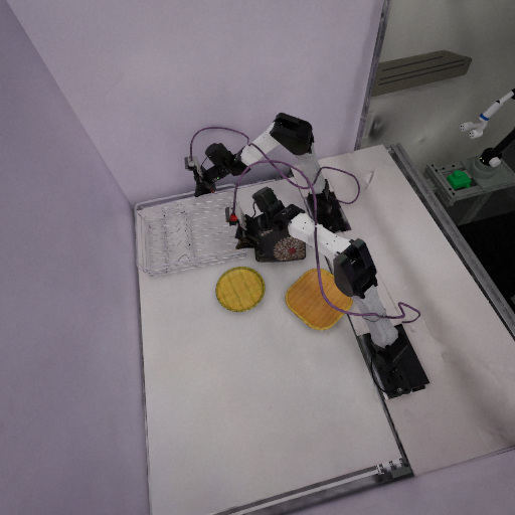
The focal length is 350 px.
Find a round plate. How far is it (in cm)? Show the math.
Position in the image: (238, 288)
Edges: (215, 289), (265, 289)
Apparent size = 265 − 215 = 50 px
True size ≈ 18.2 cm
Distance from the camera = focal length × true size ÷ apparent size = 350 × 18.2 ÷ 50 = 127.4 cm
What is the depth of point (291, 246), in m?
1.336
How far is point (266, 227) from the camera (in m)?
1.059
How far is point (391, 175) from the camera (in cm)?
147.9
